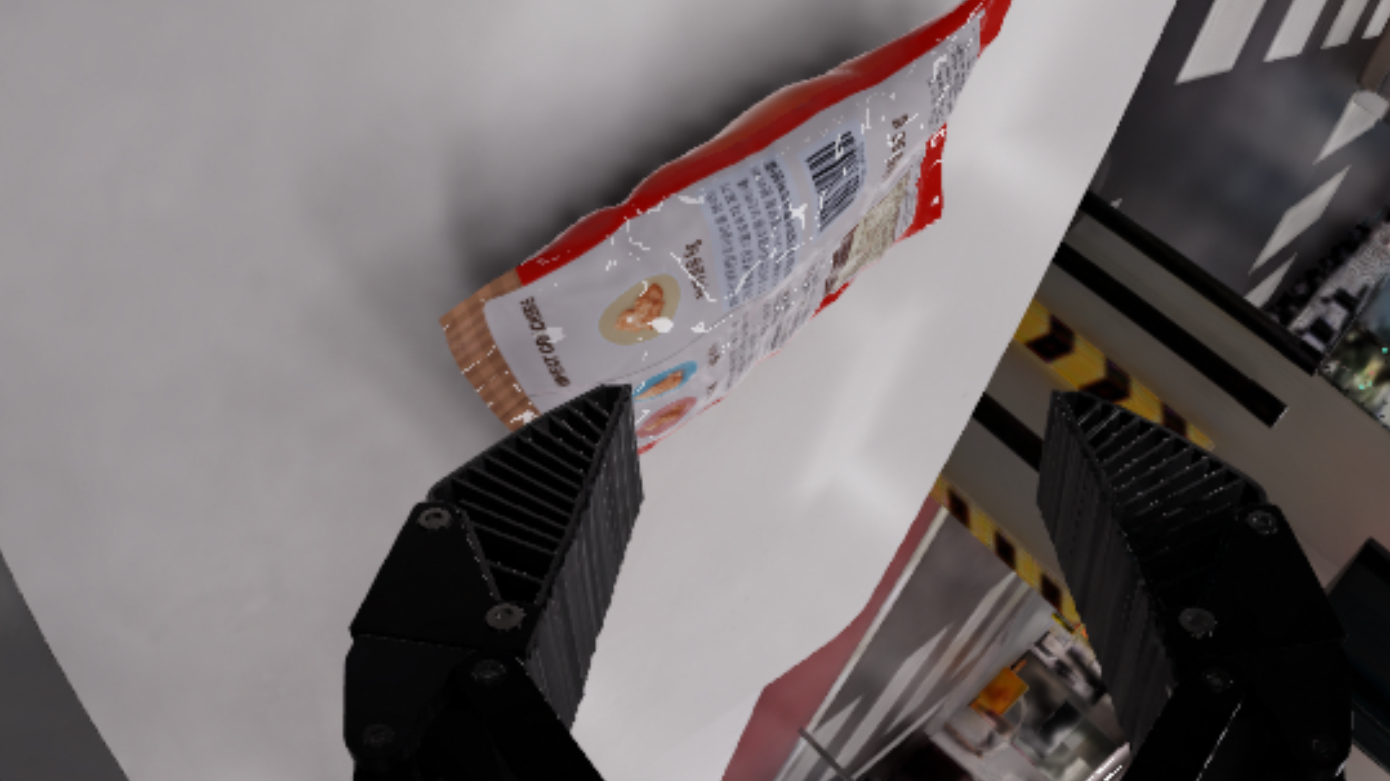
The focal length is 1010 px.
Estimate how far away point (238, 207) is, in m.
0.216
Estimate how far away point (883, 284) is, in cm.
50.0
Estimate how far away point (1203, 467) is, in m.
0.154
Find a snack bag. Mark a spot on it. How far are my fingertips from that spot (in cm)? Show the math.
Where the fingertips would meet: at (839, 416), depth ≈ 19.3 cm
Snack bag: at (553, 338), depth ≈ 27.8 cm
Forward = object depth − fingertip depth = 27.8 − 19.3 = 8.5 cm
Right of the fingertips ≈ -7.8 cm
Down from the fingertips ≈ -1.1 cm
Straight-line distance = √(forward² + right² + down²) = √(8.5² + (-7.8)² + (-1.1)²) = 11.6 cm
